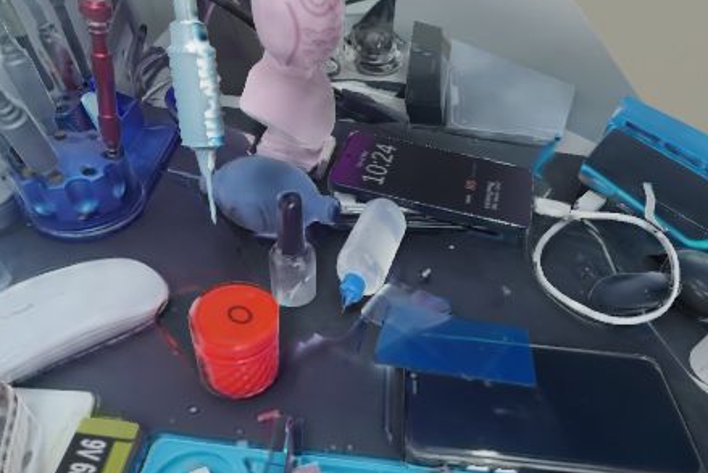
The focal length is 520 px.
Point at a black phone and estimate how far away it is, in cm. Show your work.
Pixel: (555, 428)
Edge pixels: (403, 397), (687, 430)
Apparent size = sqrt((687 - 403)^2 + (430 - 397)^2) = 286 px
Real size: about 14.9 cm
Distance = focal length * real size / apparent size = 520 * 14.9 / 286 = 27.1 cm
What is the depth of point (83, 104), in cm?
37.7
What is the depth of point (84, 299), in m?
0.28
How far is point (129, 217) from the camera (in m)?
0.36
